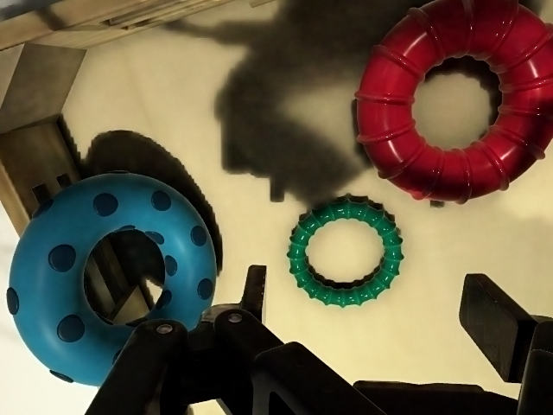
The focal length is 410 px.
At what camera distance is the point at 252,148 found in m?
0.216

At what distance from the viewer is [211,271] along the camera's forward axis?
212 mm

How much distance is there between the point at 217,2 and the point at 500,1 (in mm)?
121

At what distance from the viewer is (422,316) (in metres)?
0.244

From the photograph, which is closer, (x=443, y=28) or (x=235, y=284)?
(x=443, y=28)

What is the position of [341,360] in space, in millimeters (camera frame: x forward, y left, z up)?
(256, -41, -95)

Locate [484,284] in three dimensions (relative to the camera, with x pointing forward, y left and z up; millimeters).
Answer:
(146, -74, -27)

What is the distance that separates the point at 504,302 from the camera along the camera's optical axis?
0.439 feet

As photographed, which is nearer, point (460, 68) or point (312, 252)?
point (460, 68)

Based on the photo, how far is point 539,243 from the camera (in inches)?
8.99

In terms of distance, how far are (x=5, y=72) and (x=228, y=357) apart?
13.8cm

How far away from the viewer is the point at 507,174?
0.622 feet

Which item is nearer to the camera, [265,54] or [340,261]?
[265,54]

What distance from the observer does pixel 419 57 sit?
17.5 centimetres

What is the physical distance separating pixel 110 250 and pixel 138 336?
0.462ft

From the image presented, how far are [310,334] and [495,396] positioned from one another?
0.165 m

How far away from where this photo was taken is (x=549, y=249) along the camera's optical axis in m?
0.229

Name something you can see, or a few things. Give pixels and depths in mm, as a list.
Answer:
- blue ring (54,306): 156 mm
- dark green ring (311,224): 217 mm
- red ring (388,125): 184 mm
